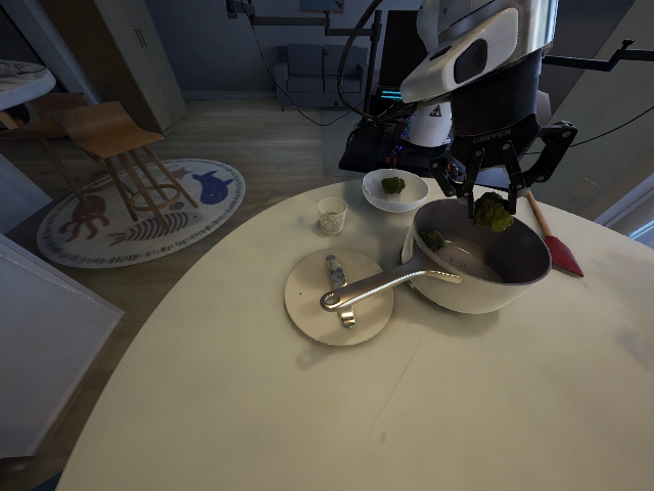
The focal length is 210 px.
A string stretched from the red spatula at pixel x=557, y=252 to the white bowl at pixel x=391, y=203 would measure 0.37 m.
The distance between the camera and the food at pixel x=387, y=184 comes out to 0.59 m.
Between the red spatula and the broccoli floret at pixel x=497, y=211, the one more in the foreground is the broccoli floret.
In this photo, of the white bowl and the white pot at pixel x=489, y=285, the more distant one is the white bowl.
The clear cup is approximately 0.06 m in width.
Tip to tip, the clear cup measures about 0.09 m.
